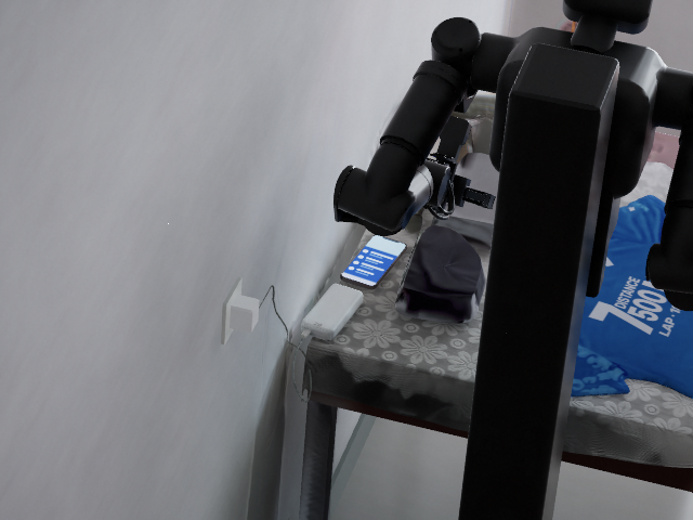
The depth of the white power bank at (x=332, y=319) is 15.4 feet.
The segment joining the white power bank at (x=332, y=319) and the smartphone at (x=366, y=267) has a length of 0.7 feet.
The span of the white power bank at (x=332, y=319) from edge to edge is 0.2 feet.
